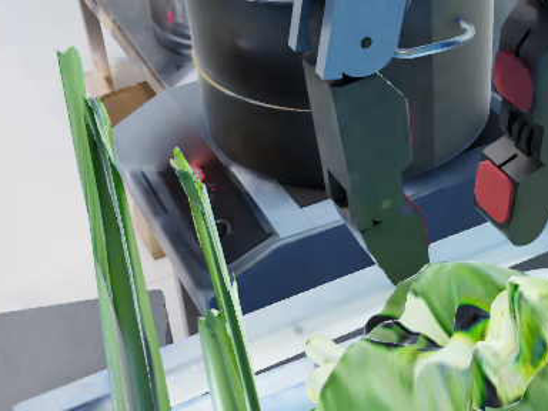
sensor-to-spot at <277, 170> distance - 1.3 m
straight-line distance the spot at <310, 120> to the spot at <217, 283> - 0.8 m
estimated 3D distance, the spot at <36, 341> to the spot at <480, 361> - 0.9 m
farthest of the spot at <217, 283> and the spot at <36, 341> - the spot at <36, 341>
